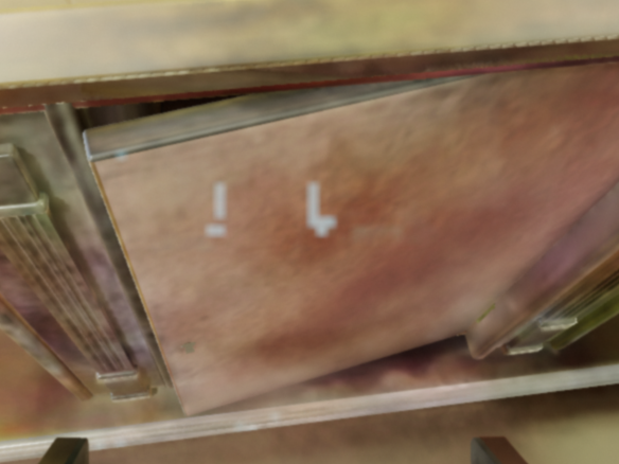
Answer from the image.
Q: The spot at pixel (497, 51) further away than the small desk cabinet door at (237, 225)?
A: no
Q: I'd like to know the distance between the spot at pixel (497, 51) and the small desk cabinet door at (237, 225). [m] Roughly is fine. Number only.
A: 0.07
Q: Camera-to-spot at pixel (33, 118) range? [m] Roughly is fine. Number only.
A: 0.11
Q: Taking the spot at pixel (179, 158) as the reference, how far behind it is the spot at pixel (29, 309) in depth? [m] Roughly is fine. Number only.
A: 0.08
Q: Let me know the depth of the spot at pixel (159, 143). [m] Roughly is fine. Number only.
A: 0.10
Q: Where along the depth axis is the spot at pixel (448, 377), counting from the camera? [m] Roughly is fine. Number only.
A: 0.32
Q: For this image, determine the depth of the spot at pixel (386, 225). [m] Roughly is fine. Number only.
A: 0.17
